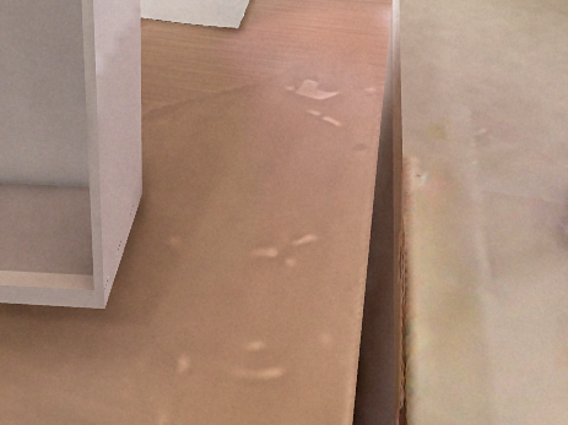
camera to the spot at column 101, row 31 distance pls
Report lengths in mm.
226 millimetres
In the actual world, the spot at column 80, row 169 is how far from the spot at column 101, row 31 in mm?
169 millimetres
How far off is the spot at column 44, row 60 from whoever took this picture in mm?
334 millimetres
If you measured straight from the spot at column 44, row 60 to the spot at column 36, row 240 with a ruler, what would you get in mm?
125 millimetres
